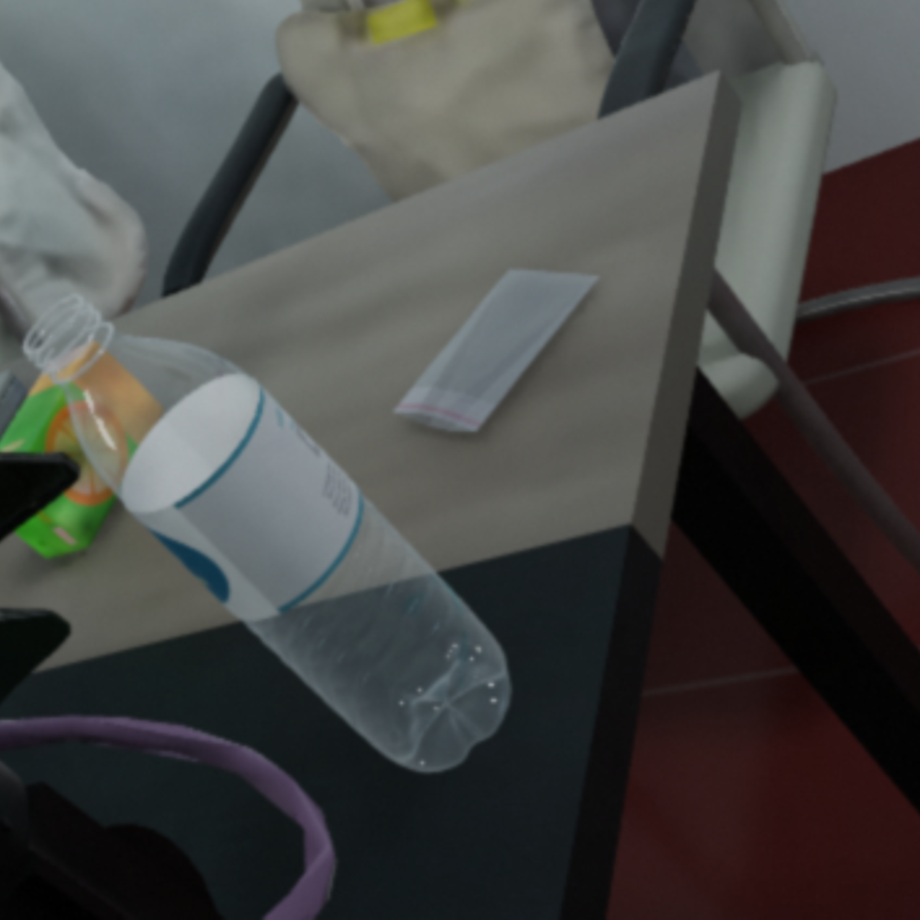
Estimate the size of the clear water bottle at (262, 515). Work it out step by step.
Physical size ≈ 21.9 cm
Endpoints: (53, 306), (484, 737)
Size in the image = sqrt((484 - 53)^2 + (737 - 306)^2) = 610 px
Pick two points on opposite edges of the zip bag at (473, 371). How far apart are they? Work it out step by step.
Physical size ≈ 9.9 cm
Endpoints: (431, 425), (553, 273)
Size in the image = sqrt((553 - 431)^2 + (425 - 273)^2) = 195 px
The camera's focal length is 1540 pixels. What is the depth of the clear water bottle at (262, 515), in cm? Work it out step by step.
Depth = focal length * physical size / size in the image = 1540 * 21.9 / 610 = 55.3 cm
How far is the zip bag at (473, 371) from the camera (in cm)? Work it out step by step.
Depth = focal length * physical size / size in the image = 1540 * 9.9 / 195 = 78.2 cm
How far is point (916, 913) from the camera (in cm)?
124.7
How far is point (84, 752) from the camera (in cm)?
73.9
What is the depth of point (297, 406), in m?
0.847
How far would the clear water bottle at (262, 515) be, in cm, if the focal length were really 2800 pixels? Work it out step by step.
Depth = focal length * physical size / size in the image = 2800 * 21.9 / 610 = 100.5 cm
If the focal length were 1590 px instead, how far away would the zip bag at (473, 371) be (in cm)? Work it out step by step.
Depth = focal length * physical size / size in the image = 1590 * 9.9 / 195 = 80.7 cm
